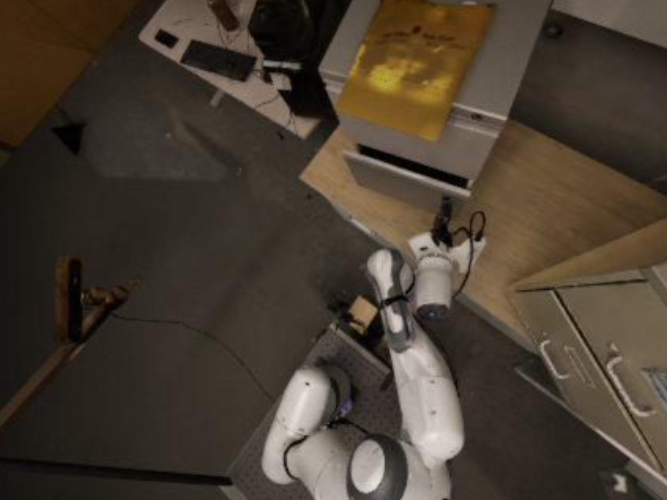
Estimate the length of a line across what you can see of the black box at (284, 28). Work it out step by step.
Actual span ≈ 23.9 cm
Endpoints: (247, 25), (315, 31)
Apparent span = √((315 - 247)² + (31 - 25)²) = 68 px
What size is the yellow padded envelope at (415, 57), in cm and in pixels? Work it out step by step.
Actual span ≈ 21.6 cm
Endpoints: (364, 36), (465, 77)
Apparent span = √((465 - 364)² + (77 - 36)²) = 109 px
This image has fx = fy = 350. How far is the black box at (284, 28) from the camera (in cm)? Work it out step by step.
Distance from the camera = focal length · actual span / apparent span = 350 · 23.9 / 68 = 123.0 cm
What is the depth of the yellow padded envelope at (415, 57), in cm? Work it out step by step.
Distance from the camera = focal length · actual span / apparent span = 350 · 21.6 / 109 = 69.4 cm
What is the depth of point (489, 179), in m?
1.255
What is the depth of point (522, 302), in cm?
97.1
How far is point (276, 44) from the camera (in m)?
1.229
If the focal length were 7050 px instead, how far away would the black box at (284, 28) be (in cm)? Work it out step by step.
Distance from the camera = focal length · actual span / apparent span = 7050 · 23.9 / 68 = 2477.9 cm
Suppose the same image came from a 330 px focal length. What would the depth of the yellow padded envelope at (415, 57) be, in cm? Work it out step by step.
Distance from the camera = focal length · actual span / apparent span = 330 · 21.6 / 109 = 65.4 cm
